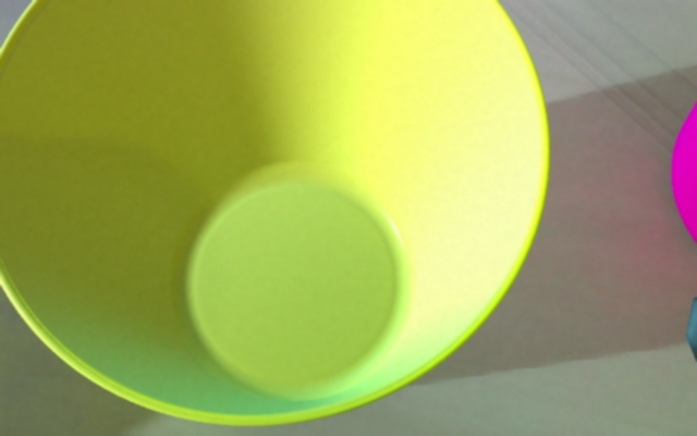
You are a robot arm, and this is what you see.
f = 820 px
From this vantage point, how far off is point <688, 332>? Use millimetres.
81

From this vantage point, how far off is point <695, 341>? Use millimetres.
80

